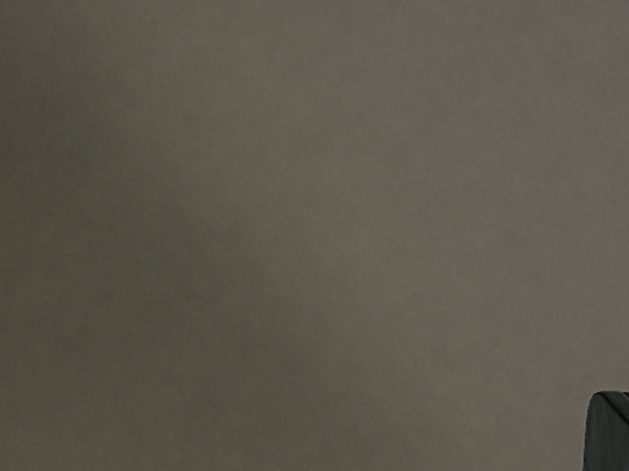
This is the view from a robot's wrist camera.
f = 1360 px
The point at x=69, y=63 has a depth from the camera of 253 millimeters.
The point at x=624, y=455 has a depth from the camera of 110 millimeters.
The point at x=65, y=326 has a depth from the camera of 254 millimeters.
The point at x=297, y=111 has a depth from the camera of 250 millimeters.
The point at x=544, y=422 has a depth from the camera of 247 millimeters.
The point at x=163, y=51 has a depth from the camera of 252 millimeters.
